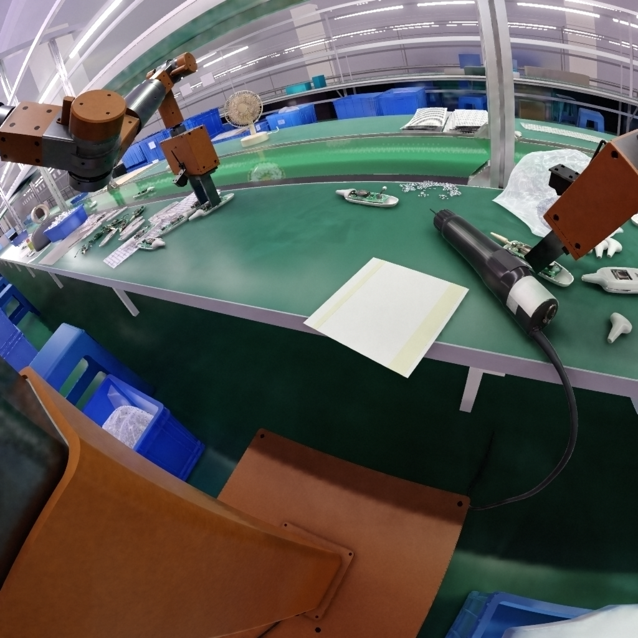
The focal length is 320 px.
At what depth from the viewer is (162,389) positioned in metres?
1.356

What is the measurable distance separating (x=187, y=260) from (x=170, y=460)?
2.540 ft

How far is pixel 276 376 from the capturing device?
1265 mm

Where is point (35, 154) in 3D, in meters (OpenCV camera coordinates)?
(-0.309, -0.179, 0.216)

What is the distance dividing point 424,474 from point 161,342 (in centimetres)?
144.1

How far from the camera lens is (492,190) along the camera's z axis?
444mm

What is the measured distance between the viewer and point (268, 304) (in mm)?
364

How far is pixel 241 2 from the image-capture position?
507 millimetres

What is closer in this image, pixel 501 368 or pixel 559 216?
pixel 559 216

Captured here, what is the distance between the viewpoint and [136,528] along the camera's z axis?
0.121 meters

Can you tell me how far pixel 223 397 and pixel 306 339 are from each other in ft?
1.413

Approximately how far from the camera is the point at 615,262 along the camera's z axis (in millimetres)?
273

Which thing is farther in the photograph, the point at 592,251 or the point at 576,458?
the point at 576,458

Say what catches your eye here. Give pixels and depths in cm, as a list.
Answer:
- white paper (384,319): 30.3 cm
- black electric screwdriver (490,255): 27.7 cm

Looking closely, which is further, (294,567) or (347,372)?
(347,372)

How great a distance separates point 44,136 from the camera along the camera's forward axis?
0.668 feet

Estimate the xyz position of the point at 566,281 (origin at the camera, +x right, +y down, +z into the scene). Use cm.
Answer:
(27.1, -4.1, 27.5)

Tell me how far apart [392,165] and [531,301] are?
481mm
